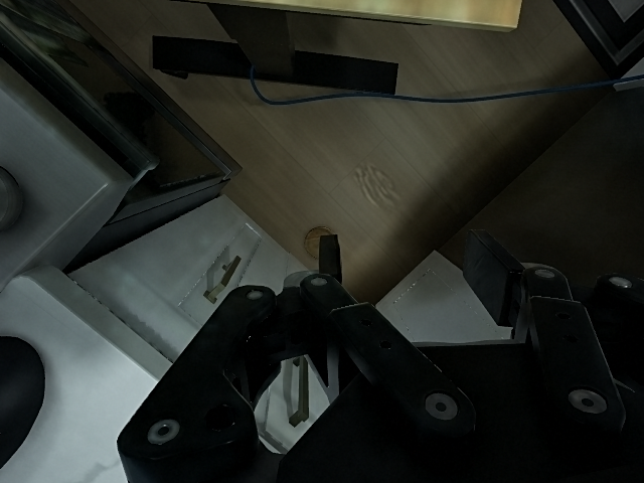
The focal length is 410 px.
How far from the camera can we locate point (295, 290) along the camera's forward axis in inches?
5.03

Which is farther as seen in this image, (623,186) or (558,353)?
(623,186)

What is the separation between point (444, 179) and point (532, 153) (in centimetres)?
27.1

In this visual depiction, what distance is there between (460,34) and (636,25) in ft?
1.62

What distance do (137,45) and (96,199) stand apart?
3.246 feet

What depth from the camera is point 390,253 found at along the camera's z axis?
1247 millimetres

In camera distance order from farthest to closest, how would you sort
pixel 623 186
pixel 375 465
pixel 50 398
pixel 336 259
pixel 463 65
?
1. pixel 463 65
2. pixel 623 186
3. pixel 50 398
4. pixel 336 259
5. pixel 375 465

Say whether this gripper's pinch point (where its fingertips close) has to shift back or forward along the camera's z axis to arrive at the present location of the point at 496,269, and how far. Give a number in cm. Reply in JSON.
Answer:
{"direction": "back", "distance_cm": 3.4}

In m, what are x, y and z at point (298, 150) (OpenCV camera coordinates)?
(-0.068, -0.262, 1.169)

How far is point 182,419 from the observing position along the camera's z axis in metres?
0.07

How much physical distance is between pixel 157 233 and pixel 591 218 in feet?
2.41

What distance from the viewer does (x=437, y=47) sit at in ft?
3.70

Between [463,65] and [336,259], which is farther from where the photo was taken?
[463,65]

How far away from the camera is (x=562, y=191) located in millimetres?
870

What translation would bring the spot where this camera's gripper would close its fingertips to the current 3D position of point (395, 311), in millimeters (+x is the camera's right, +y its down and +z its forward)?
(154, 172, 855)

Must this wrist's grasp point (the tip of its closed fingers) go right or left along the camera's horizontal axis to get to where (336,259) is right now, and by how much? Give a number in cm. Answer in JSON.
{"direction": "left", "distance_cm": 2.7}

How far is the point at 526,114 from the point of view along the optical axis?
3.860 ft

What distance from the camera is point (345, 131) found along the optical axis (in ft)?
3.82

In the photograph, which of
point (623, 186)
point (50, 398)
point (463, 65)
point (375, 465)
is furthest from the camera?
point (463, 65)

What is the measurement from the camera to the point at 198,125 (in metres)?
1.12

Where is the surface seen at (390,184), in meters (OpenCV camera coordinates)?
(0.204, -0.168, 1.202)

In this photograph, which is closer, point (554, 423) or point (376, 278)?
point (554, 423)

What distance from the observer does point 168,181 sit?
540mm

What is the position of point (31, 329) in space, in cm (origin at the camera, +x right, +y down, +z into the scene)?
(-21.2, 6.4, 29.7)

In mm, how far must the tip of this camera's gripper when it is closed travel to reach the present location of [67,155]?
256

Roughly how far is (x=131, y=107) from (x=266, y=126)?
49.5cm

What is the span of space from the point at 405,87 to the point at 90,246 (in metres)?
0.97
